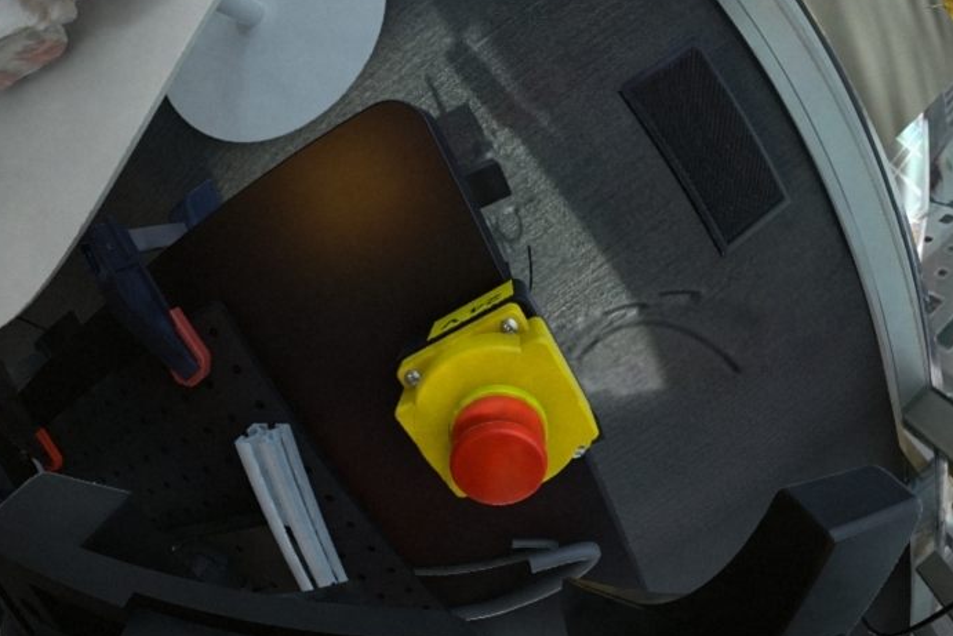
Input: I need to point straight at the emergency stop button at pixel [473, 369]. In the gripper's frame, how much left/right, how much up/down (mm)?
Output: 5 to the right, 53 up
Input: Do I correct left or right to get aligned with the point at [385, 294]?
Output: left
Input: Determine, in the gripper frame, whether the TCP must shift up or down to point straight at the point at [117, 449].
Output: down
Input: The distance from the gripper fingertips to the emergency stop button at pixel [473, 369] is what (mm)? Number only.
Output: 84
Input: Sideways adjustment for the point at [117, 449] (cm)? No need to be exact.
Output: 26 to the left
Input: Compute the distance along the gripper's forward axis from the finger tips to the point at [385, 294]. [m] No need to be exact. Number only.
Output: 0.13
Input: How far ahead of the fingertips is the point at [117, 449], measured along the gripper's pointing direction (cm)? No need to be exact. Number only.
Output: 14
